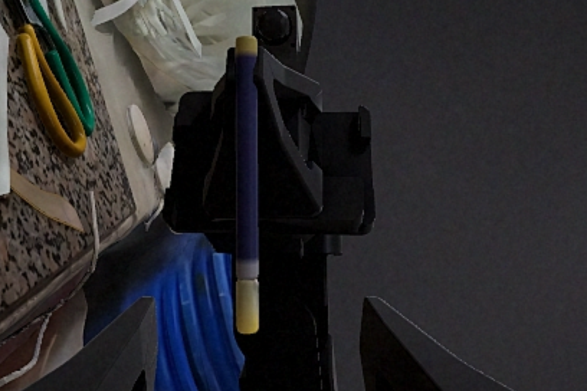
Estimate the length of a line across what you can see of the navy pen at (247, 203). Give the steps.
Actual size ~ 10.5 cm
Edges: (247, 36), (247, 333)
Apparent size = 333 - 36 = 297 px
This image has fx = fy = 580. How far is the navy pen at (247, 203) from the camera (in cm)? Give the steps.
Distance = focal length * actual size / apparent size = 580 * 10.5 / 297 = 20.5 cm
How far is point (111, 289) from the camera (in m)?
0.866
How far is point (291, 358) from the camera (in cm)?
33.4
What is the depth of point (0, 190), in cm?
32.2
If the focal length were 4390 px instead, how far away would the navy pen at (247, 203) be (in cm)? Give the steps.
Distance = focal length * actual size / apparent size = 4390 * 10.5 / 297 = 155.2 cm
